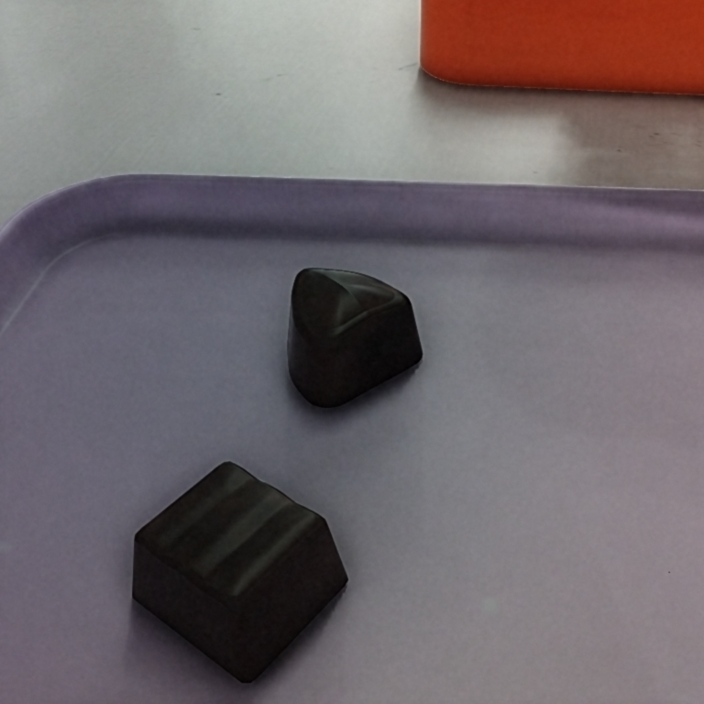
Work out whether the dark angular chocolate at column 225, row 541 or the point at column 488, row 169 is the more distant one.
point at column 488, row 169
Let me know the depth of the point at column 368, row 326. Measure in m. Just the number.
0.182
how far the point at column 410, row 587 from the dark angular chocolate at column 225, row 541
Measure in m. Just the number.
0.034
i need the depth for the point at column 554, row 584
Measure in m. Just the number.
0.150
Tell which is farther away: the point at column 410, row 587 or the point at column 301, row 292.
point at column 301, row 292
